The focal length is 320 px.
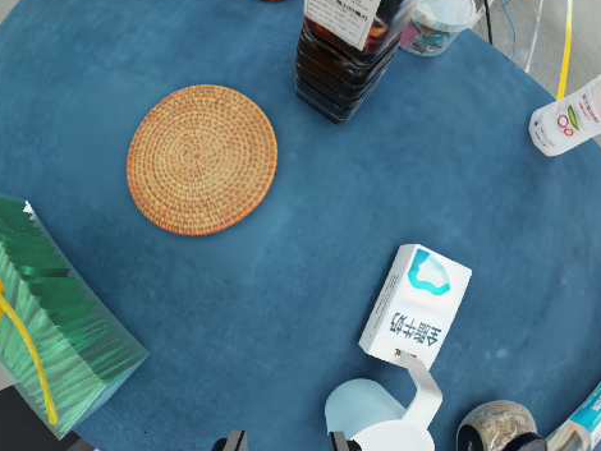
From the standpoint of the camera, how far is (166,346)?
0.935 feet

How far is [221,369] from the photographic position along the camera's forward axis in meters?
0.29

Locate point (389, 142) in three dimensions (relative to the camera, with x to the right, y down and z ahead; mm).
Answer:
(91, -85, 316)

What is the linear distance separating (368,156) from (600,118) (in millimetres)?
262

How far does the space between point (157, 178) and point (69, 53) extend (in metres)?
0.25

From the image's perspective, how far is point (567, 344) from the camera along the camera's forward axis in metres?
0.31

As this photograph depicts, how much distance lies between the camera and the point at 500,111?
330 millimetres

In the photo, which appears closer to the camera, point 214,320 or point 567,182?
point 214,320

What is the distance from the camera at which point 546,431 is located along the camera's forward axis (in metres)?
0.29

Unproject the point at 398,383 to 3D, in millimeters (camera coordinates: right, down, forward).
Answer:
(101, 162, 294)

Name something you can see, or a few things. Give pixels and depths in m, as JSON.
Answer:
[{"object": "spice jar", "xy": [481, 445], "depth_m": 0.234}, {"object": "white drink bottle", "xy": [582, 120], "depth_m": 0.242}, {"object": "white milk carton", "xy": [405, 298], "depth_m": 0.260}, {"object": "round woven coaster", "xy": [180, 151], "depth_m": 0.299}]

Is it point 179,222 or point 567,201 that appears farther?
point 567,201

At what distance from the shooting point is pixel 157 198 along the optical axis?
0.29 m

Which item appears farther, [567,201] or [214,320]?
[567,201]

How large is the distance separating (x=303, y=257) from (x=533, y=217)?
0.28m

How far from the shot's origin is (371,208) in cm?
30.8

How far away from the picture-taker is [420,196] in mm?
313

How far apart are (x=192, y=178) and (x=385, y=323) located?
22.1 cm
